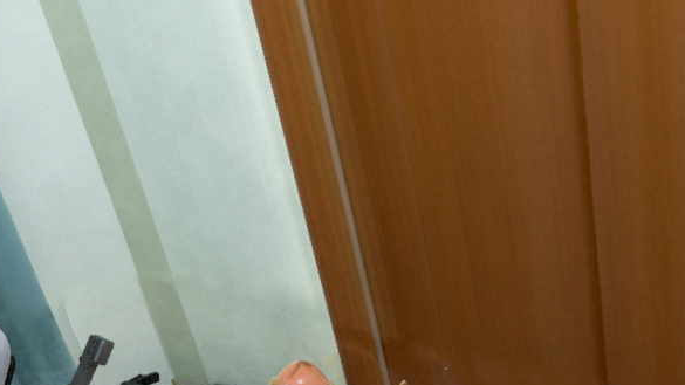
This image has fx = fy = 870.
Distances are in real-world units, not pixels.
What is the distance between pixel (550, 205) and pixel (324, 279), measured point to point?
=> ~0.45 metres.
Which is at a greater distance from the camera, pixel (583, 198) or pixel (342, 169)?
=> Pixel (342, 169).
I'd like to know the distance between pixel (310, 122) and pixel (342, 169).
=> ~0.09 metres.
Tell me how far it is between pixel (13, 239) and pixel (278, 39).
=> ~0.58 metres.
Pixel (550, 205) vs pixel (324, 279): is the first one nearer the camera?
=> Yes.
